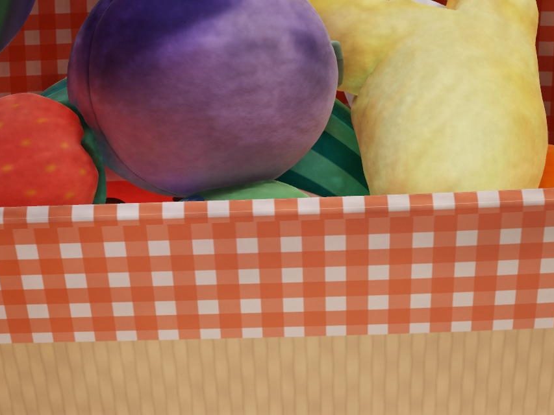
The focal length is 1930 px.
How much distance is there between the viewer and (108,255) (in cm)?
46.6

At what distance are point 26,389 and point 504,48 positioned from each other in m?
0.16

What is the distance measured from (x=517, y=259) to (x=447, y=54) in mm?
80

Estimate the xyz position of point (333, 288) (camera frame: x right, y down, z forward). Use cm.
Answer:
(1.4, 2.0, 47.7)

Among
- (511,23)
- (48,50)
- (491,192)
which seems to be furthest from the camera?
(48,50)

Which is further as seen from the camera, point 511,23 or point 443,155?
point 511,23

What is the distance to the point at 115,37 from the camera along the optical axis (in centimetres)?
50.9

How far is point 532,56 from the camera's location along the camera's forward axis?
55.5 cm

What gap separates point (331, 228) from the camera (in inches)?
18.17

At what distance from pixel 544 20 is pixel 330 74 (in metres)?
0.12

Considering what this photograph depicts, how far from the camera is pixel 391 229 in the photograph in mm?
463

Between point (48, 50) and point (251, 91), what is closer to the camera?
point (251, 91)

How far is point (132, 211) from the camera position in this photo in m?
0.46

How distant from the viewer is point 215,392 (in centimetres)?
50.6

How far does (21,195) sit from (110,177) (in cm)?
7.6

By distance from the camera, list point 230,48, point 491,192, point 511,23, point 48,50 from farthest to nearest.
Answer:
point 48,50
point 511,23
point 230,48
point 491,192

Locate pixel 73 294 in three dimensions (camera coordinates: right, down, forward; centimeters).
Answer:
(-5.0, 2.2, 47.6)

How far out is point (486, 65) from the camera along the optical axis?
0.53m

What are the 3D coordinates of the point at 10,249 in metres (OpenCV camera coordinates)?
(-0.064, 0.010, 0.464)

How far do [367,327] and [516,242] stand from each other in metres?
0.05

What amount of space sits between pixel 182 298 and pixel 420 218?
0.06m

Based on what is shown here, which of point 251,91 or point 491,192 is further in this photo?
point 251,91

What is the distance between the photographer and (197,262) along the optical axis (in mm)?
469
